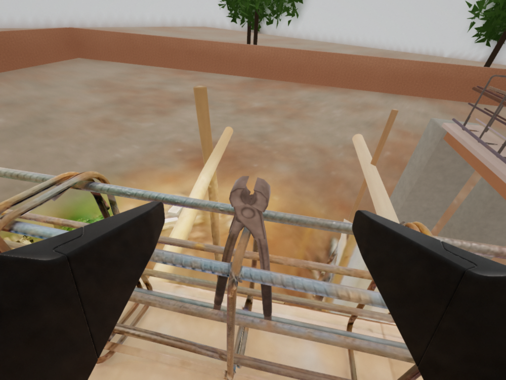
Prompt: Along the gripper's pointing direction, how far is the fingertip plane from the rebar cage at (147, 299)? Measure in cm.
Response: The gripper's remaining advance to be level with the rebar cage at (147, 299) is 9 cm.

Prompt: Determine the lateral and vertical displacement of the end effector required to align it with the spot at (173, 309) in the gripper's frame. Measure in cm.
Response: To line the gripper up with the spot at (173, 309) in its own frame, it should move 8 cm left and 15 cm down.

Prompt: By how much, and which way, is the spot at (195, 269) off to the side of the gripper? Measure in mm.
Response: The left/right gap between the gripper fingers and the spot at (195, 269) measures 51 mm left.

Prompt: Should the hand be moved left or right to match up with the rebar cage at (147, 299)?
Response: Relative to my fingers, the rebar cage at (147, 299) is on my left.

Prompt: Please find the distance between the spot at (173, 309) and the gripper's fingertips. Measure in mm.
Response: The gap from the gripper tips to the spot at (173, 309) is around 189 mm.

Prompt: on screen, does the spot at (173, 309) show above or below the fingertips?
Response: In the photo, the spot at (173, 309) is below the fingertips.

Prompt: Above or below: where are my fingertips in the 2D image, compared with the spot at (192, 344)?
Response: In the 2D image, the fingertips are above the spot at (192, 344).

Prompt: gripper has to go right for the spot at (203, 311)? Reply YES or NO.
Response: NO

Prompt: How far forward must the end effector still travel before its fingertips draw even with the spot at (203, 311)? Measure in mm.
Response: Only counting the approach direction, the spot at (203, 311) is forward of the fingertip plane by 78 mm.

